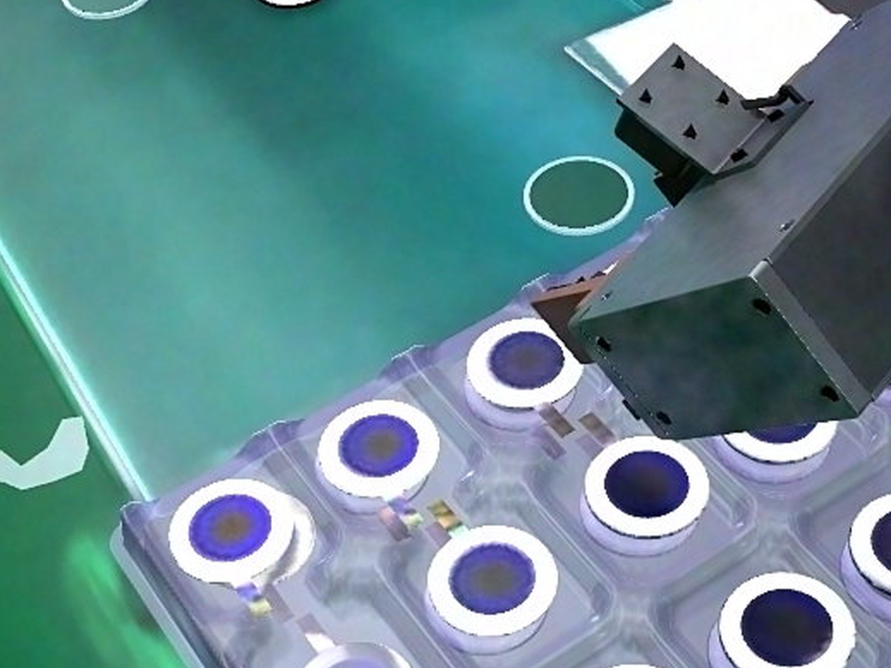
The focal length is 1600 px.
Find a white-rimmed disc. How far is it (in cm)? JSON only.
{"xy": [474, 565], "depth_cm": 52.5}
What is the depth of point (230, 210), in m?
0.69
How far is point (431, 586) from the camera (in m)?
0.52
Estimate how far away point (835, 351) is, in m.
0.37
